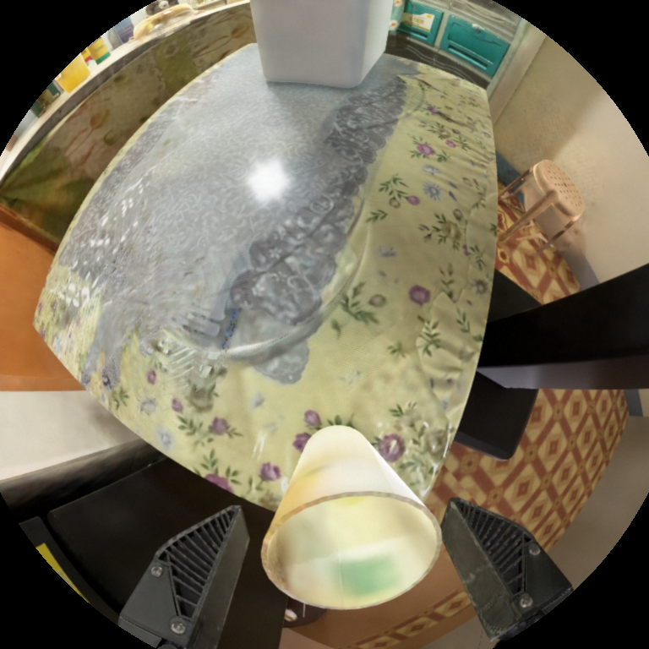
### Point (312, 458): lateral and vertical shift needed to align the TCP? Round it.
Left by 0.02 metres; up by 0.02 metres

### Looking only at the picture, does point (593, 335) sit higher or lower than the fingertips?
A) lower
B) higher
B)

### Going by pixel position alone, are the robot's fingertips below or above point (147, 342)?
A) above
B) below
B)

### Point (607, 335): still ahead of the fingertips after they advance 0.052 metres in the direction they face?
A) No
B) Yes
B)

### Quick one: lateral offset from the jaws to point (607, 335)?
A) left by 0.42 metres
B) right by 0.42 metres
B)

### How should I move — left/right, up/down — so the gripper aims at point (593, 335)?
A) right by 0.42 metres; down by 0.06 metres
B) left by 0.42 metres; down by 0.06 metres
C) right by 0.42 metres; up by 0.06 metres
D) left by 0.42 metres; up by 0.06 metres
C)

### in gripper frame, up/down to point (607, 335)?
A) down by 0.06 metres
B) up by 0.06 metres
B)

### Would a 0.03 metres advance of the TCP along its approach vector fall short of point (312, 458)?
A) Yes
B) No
B)

